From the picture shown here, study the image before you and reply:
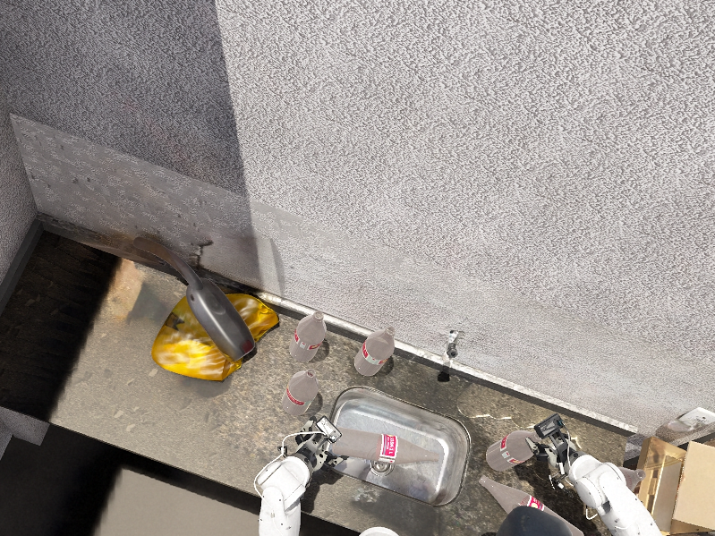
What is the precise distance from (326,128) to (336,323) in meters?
0.99

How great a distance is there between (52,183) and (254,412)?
0.85 meters

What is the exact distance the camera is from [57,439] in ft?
10.89

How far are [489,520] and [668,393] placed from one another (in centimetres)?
61.8

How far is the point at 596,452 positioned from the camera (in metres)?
2.77

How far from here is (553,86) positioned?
1.50 m

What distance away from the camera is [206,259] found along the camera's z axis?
2.59 metres

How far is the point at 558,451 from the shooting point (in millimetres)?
2267

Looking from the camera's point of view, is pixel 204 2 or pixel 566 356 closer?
pixel 204 2

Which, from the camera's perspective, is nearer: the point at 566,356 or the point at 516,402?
the point at 566,356

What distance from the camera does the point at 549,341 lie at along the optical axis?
238.8cm

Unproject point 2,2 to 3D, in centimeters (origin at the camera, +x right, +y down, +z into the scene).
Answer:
(-69.1, -51.7, 173.2)

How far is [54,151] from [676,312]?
153.9 cm

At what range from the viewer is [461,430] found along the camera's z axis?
2740 mm

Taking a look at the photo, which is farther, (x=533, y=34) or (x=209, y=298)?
(x=209, y=298)

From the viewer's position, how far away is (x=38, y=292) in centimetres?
261.6

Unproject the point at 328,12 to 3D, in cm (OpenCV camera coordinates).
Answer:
(-4.7, -42.1, 148.9)
